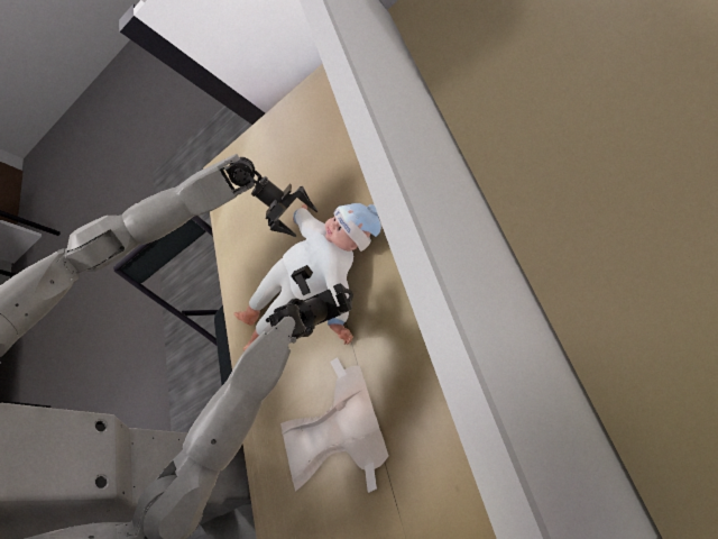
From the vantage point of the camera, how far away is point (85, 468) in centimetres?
107.4

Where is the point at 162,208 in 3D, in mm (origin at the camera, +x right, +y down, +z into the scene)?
(-495, -154, 1323)

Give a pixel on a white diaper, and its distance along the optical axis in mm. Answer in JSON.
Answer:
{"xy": [358, 425], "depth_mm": 1203}

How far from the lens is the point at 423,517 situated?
1.05 metres

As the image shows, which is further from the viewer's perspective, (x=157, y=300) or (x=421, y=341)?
(x=157, y=300)

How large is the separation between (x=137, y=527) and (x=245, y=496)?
0.48m

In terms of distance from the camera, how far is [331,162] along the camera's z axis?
154.5 cm

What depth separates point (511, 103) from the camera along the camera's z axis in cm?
123.8

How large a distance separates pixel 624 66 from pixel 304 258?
0.83 metres

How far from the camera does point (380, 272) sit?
1310 millimetres

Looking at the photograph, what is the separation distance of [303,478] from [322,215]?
27.48 inches

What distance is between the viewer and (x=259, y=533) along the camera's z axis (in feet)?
4.20

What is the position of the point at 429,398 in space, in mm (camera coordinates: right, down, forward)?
(150, 275, 1128)

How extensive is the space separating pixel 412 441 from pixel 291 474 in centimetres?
34.7

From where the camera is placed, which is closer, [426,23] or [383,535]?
[383,535]

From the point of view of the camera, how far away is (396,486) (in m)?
1.11

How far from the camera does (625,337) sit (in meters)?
0.94

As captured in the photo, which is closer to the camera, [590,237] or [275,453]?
[590,237]
